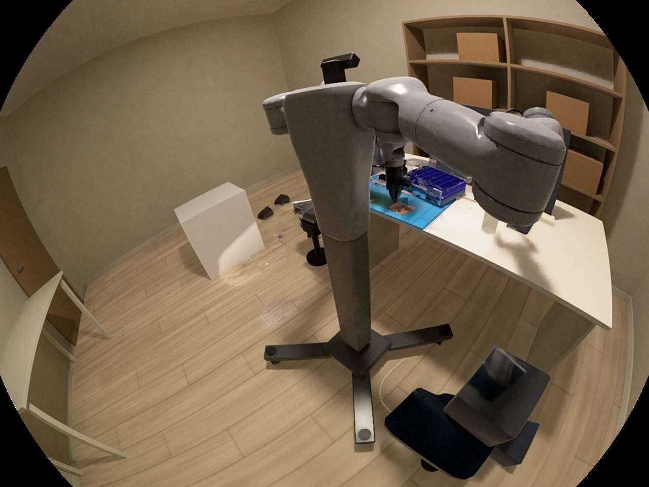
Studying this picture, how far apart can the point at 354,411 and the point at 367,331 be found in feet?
1.268

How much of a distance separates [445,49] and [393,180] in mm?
1654

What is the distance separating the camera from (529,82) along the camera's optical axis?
100.8 centimetres

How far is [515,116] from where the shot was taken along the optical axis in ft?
0.571

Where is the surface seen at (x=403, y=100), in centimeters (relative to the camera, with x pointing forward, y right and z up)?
(32.8, 12.7, 23.0)

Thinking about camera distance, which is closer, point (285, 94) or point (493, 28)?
point (285, 94)

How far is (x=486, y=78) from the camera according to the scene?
1263 mm

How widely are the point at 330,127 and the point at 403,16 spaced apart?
6.998 feet

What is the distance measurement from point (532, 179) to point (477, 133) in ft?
0.260

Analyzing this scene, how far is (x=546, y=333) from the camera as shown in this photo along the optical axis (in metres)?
0.826

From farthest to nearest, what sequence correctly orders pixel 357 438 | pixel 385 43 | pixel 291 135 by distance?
pixel 385 43, pixel 357 438, pixel 291 135

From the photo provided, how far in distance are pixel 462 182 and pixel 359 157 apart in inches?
24.34

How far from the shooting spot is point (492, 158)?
193 mm

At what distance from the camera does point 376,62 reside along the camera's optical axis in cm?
193.5

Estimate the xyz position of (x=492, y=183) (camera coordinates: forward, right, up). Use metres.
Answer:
(0.205, 0.176, 0.062)

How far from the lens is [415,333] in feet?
3.868

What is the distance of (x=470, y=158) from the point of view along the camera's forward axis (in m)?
0.220

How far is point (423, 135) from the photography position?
0.292 metres

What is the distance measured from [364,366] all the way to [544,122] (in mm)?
1155

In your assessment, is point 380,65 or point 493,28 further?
point 380,65

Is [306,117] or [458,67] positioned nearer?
[306,117]

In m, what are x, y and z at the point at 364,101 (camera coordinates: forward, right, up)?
(0.423, 0.080, 0.284)

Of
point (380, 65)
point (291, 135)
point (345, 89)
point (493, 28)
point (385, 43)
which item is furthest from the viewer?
point (380, 65)
